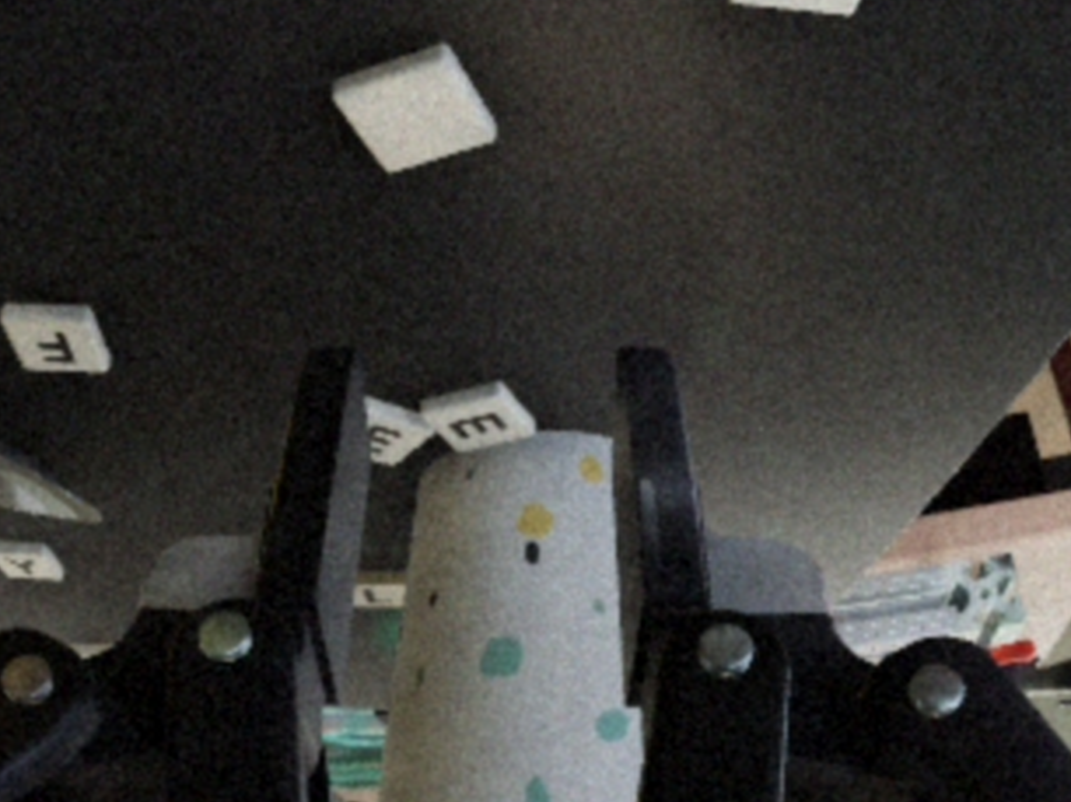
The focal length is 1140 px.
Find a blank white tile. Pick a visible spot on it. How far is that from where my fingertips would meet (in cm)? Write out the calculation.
Where the fingertips would meet: pixel (490, 403), depth ≈ 13.9 cm
Blank white tile: pixel (449, 120), depth ≈ 16.8 cm
Ahead = object depth - fingertip depth = 16.8 - 13.9 = 2.9 cm
Right of the fingertips ≈ -0.7 cm
Down from the fingertips ≈ -3.8 cm
Total distance = √(ahead² + right² + down²) = √(2.9² + (-0.7)² + (-3.8)²) = 4.8 cm
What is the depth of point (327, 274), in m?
0.204
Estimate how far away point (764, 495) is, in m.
0.284
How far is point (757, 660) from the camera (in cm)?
9.5
